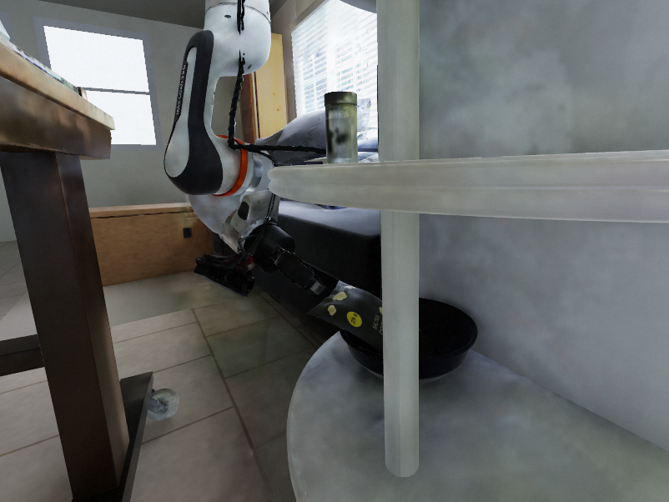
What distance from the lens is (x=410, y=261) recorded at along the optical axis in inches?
10.02

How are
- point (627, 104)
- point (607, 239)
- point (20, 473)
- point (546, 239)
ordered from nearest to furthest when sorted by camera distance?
point (627, 104) → point (607, 239) → point (546, 239) → point (20, 473)

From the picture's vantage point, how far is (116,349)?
1.262 metres

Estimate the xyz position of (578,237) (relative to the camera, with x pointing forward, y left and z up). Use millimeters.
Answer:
(331, -255, 17)

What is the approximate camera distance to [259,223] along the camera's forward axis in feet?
1.903

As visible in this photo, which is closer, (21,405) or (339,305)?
(339,305)

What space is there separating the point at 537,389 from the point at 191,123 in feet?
1.909

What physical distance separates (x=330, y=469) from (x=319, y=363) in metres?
0.168

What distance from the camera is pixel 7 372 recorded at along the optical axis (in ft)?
1.645

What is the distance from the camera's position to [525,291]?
395 mm

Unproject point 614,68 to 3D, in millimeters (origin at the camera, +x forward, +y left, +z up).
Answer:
(277, -257, 168)

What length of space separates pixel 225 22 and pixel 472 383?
2.102 ft

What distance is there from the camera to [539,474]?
11.53 inches

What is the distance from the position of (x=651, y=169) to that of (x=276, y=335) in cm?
126.9

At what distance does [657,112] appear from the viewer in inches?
10.15

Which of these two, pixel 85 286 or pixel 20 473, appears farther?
pixel 20 473

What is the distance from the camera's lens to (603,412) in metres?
0.344
